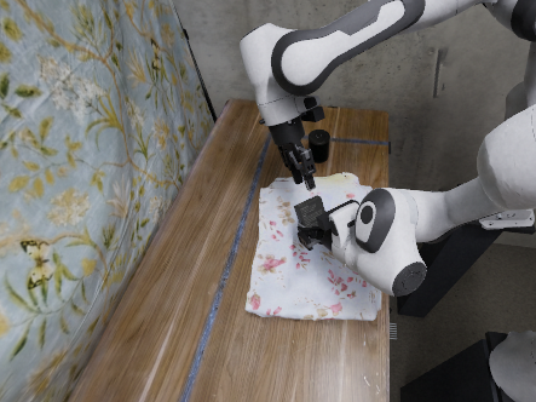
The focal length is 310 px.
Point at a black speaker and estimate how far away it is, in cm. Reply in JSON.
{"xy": [315, 137], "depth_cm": 109.1}
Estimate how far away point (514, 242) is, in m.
1.889
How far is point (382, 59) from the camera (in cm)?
117.6
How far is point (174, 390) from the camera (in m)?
0.715
